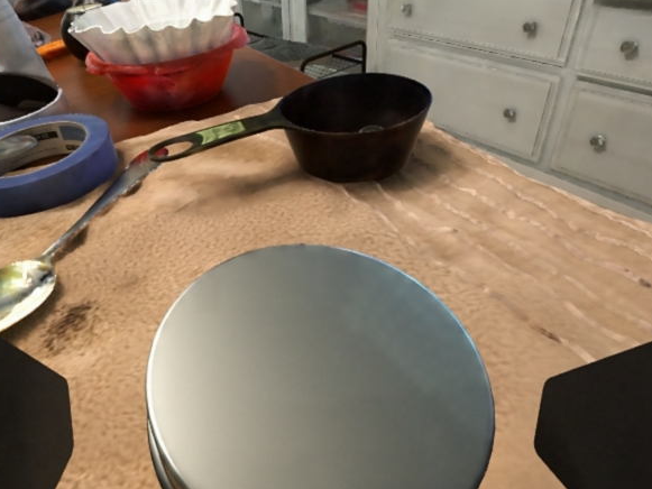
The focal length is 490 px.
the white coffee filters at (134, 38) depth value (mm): 337
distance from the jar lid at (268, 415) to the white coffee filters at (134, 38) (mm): 357
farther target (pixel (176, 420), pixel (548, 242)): pixel (548, 242)
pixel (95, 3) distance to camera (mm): 527
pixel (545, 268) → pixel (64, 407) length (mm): 217
